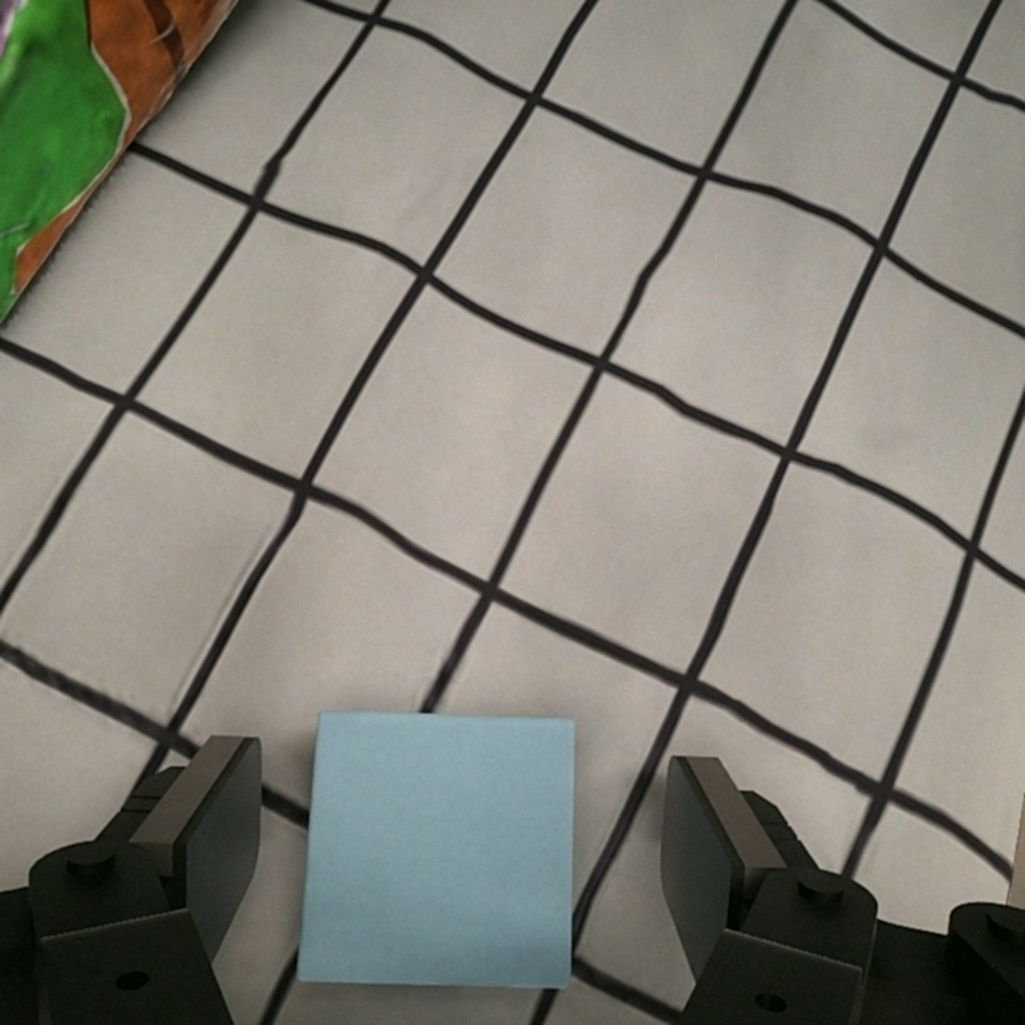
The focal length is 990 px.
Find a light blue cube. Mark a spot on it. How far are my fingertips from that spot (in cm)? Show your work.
Where the fingertips would meet: at (463, 809), depth ≈ 15.1 cm
Light blue cube: at (437, 822), depth ≈ 13.4 cm
Ahead = object depth - fingertip depth = 13.4 - 15.1 = -1.7 cm
Right of the fingertips ≈ -0.3 cm
Down from the fingertips ≈ -0.3 cm
Distance = √(ahead² + right² + down²) = √((-1.7)² + (-0.3)² + (-0.3)²) = 1.8 cm
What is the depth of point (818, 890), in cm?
10.5
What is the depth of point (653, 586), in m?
0.173
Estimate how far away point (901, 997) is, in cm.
10.1
